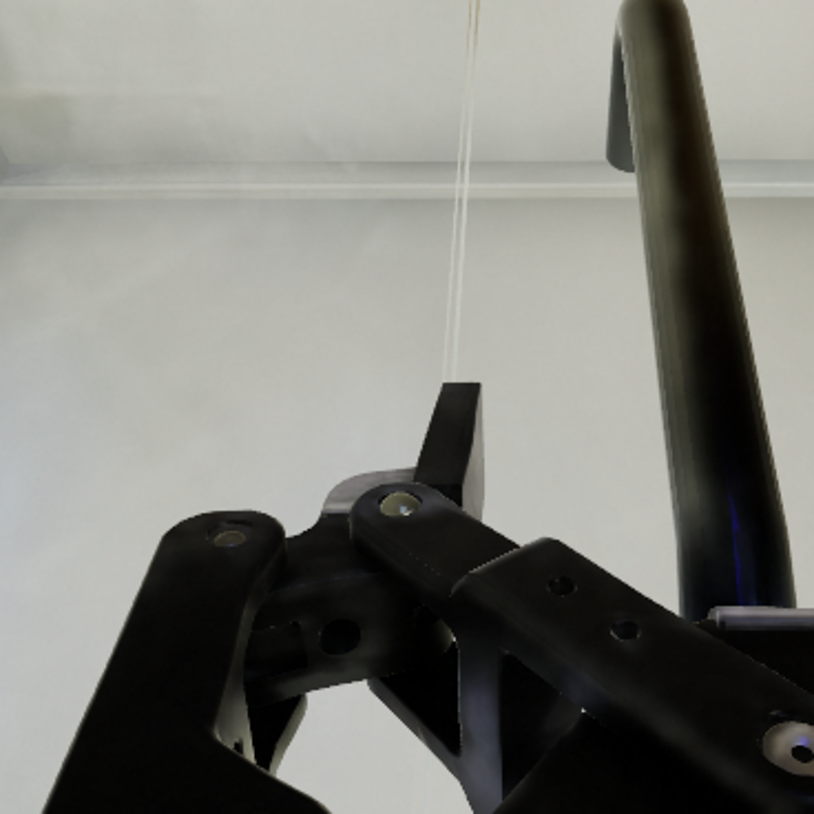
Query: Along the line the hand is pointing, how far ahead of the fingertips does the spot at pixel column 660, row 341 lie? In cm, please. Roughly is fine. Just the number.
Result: 1
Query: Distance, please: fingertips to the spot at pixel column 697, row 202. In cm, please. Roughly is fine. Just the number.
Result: 5
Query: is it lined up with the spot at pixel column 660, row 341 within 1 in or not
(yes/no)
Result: yes
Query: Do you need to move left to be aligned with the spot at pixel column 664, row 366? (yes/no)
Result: yes
